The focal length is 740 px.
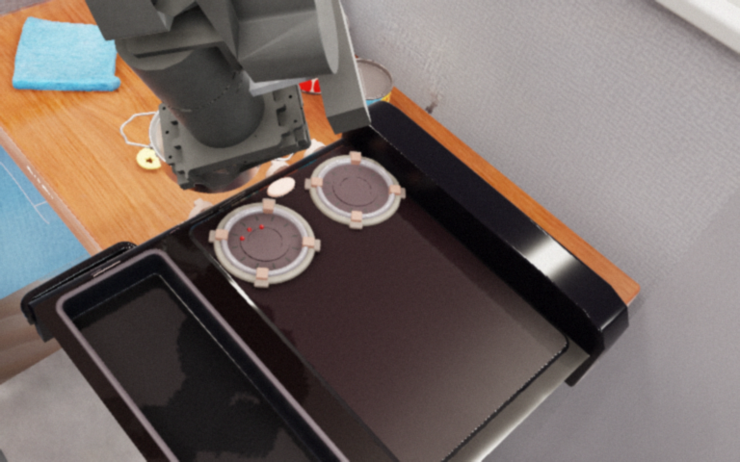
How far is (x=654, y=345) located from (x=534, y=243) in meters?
0.237

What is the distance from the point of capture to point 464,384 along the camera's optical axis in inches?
23.24

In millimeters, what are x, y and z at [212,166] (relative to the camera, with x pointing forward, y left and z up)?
(506, 108, 45)

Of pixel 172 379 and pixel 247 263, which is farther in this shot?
pixel 247 263

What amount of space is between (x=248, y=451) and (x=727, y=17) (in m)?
0.490

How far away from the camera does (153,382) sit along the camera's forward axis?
578 mm

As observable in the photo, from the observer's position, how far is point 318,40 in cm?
40.2

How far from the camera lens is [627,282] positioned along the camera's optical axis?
75.8 cm

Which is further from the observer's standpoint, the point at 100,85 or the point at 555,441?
the point at 555,441

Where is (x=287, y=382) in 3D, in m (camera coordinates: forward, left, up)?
(0.568, 0.064, -0.117)

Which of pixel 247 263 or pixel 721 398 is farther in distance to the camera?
pixel 721 398

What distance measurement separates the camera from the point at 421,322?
62.0 cm

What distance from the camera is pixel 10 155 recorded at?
2.558 feet

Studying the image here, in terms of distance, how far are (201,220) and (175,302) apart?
0.250 ft

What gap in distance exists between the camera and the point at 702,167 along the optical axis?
64.3cm

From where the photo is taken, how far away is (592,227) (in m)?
0.769

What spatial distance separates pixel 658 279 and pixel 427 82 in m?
0.332
